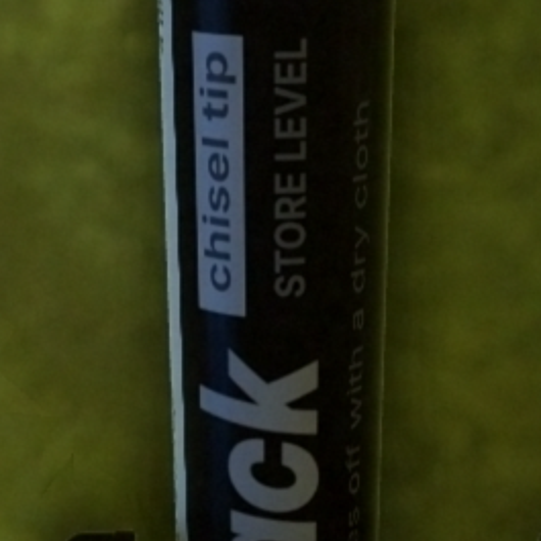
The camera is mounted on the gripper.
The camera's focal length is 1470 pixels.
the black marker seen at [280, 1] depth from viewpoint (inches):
4.1
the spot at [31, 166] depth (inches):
5.1
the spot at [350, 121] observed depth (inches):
4.3
